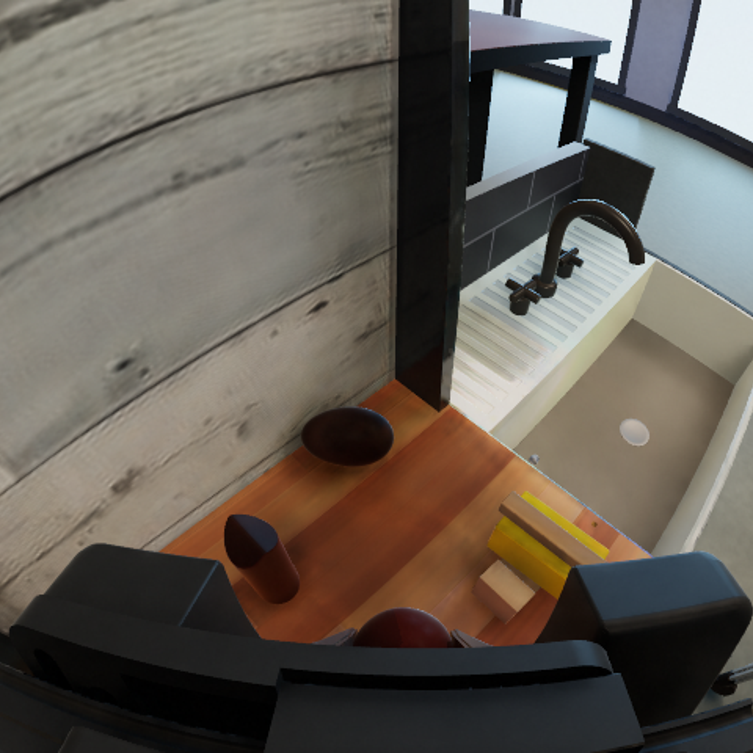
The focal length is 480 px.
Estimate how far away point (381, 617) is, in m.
0.128
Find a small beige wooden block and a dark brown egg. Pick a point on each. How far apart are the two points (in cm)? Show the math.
Small beige wooden block: at (513, 596), depth ≈ 22.8 cm
Dark brown egg: at (361, 436), depth ≈ 29.0 cm
Difference across the image ≈ 11.3 cm
Depth difference = 29.0 − 22.8 = 6.2 cm
Straight-line distance = √(difference across the image² + depth difference²) = √(11.3² + 6.2²) = 12.9 cm
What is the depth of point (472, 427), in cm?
33.8
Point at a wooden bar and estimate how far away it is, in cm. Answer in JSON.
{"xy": [559, 546], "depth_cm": 22.4}
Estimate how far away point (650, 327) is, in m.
0.545
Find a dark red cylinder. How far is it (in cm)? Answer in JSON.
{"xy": [276, 576], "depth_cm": 22.2}
